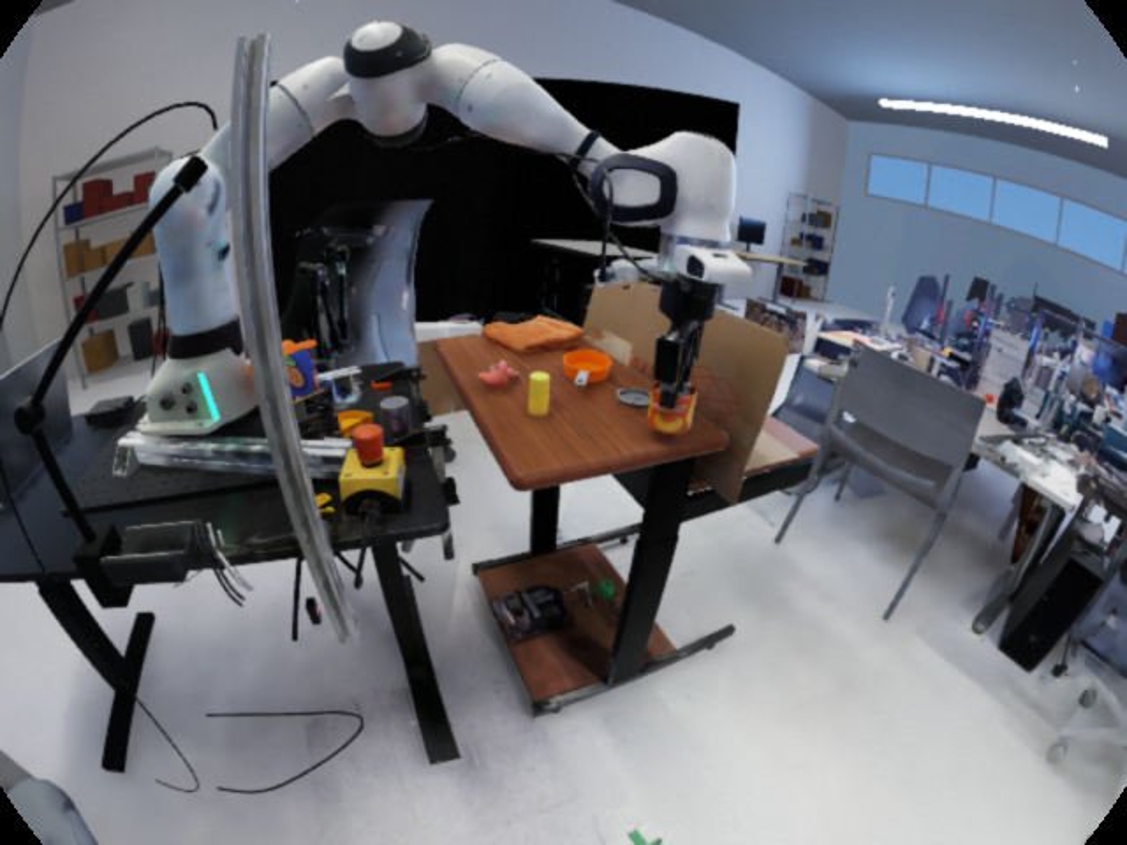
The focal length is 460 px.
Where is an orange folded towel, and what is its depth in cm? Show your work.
Pixel: (527, 337)
Edges: (494, 341), (580, 328)
Span in pixels = √((580 − 494)² + (341 − 328)²) = 87 px
Actual span ≈ 19.4 cm
Distance = focal length × actual span / span in pixels = 460 × 19.4 / 87 = 102.6 cm
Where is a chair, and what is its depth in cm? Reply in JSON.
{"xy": [891, 437], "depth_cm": 112.3}
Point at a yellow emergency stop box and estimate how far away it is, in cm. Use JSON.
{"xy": [384, 481], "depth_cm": 51.0}
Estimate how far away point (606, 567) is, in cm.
136.7
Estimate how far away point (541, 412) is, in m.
0.69
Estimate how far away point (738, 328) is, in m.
0.70
